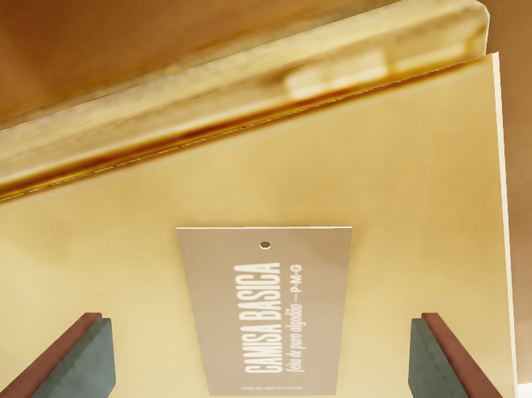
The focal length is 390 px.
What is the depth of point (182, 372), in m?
0.15
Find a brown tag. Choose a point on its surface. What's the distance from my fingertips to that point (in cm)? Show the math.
Where the fingertips would meet: at (265, 321), depth: about 11.5 cm
Brown tag: at (265, 346), depth: about 13.9 cm
Ahead = object depth - fingertip depth = 13.9 - 11.5 = 2.4 cm
Right of the fingertips: about -0.2 cm
Down from the fingertips: about 1.9 cm
Distance = sqrt(ahead^2 + right^2 + down^2) = sqrt(2.4^2 + (-0.2)^2 + 1.9^2) = 3.1 cm
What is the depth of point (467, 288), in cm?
12.7
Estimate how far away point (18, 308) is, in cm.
13.1
